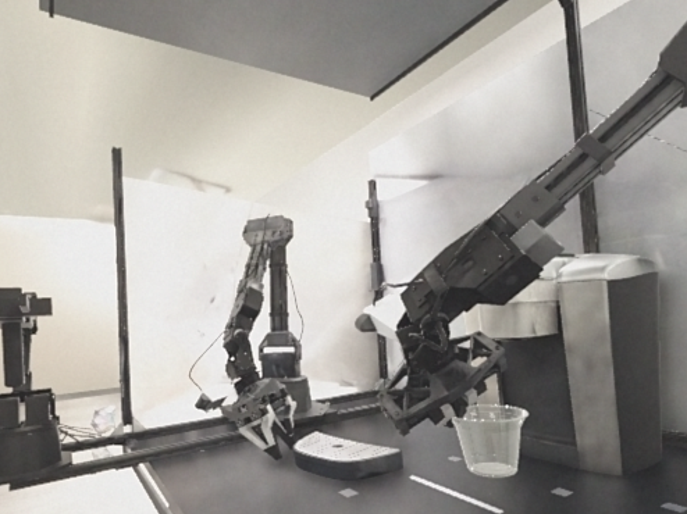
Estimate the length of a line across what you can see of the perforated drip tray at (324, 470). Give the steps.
Actual span ≈ 16.9 cm
Edges: (294, 460), (401, 468)
Span in pixels = √((401 - 294)² + (468 - 460)²) = 107 px
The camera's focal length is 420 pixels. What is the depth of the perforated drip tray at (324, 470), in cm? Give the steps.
Depth = focal length · actual span / span in pixels = 420 · 16.9 / 107 = 66.3 cm
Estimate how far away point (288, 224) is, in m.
0.96
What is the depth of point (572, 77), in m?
0.80
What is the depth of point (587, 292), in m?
0.59
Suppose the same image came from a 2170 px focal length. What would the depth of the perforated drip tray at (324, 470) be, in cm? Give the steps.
Depth = focal length · actual span / span in pixels = 2170 · 16.9 / 107 = 342.7 cm
